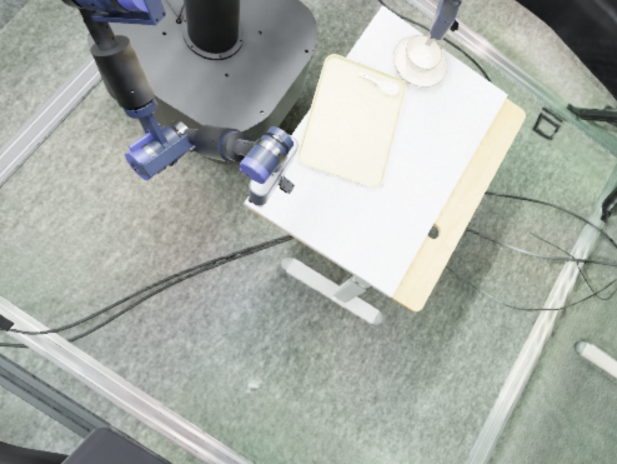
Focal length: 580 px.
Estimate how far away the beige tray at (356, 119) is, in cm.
176.0
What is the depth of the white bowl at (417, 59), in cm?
191.2
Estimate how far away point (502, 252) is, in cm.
250.2
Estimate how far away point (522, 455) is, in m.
2.352
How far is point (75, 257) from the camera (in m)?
2.024
